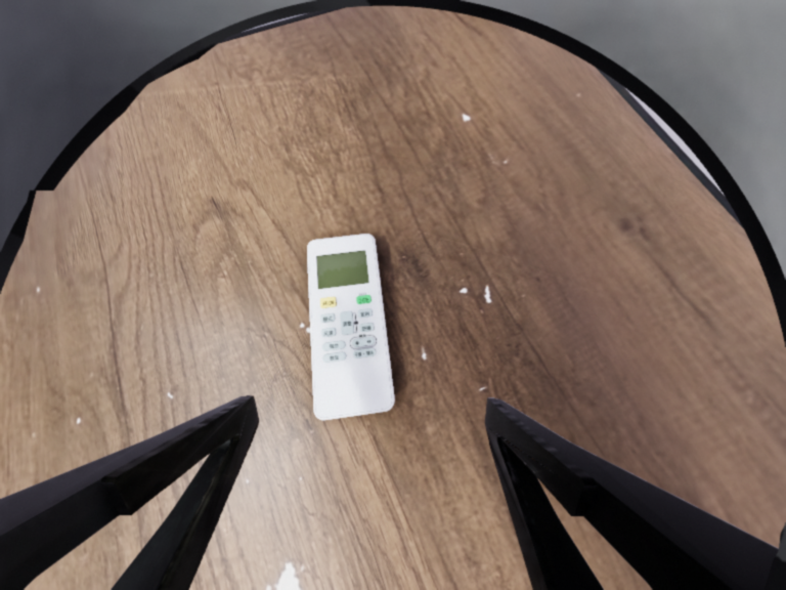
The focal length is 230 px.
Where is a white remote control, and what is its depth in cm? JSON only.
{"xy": [342, 336], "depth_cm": 16.1}
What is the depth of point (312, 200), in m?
0.21
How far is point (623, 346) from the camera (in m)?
0.18
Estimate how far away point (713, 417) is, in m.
0.17
